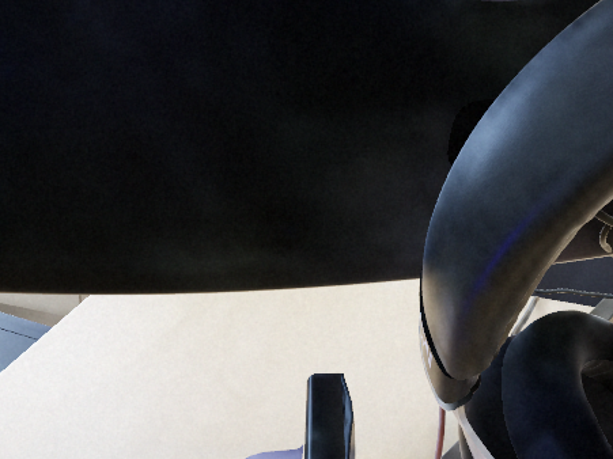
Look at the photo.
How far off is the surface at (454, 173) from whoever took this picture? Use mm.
204 mm or so.
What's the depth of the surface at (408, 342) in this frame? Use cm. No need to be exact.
About 60 cm.
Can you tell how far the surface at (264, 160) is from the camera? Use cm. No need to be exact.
Looks like 36 cm.
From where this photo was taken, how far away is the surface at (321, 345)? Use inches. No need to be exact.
I'd estimate 23 in.
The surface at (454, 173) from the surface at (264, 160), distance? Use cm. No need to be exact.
~16 cm
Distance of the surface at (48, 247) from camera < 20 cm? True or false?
False
